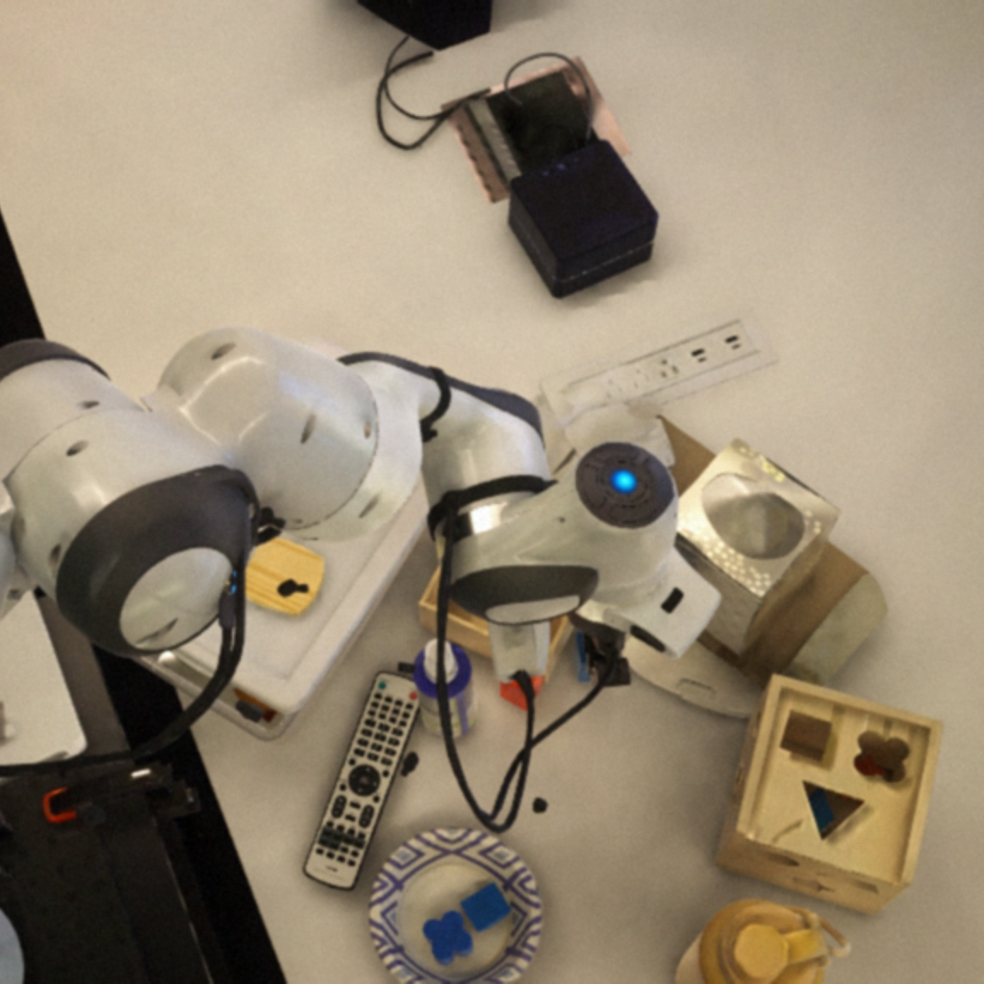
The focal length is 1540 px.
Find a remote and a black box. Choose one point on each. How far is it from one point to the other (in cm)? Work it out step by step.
Remote: pixel (333, 866), depth ≈ 137.8 cm
Black box: pixel (550, 217), depth ≈ 158.1 cm
Difference in the image plane ≈ 65.8 cm
Depth difference = 158.1 - 137.8 = 20.3 cm
Straight-line distance = sqrt(difference in the image plane^2 + depth difference^2) = sqrt(65.8^2 + 20.3^2) = 68.9 cm
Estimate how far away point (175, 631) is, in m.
0.81
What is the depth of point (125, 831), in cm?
128.7
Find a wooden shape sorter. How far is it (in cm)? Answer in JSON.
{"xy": [808, 743], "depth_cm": 138.5}
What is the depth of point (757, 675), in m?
1.39
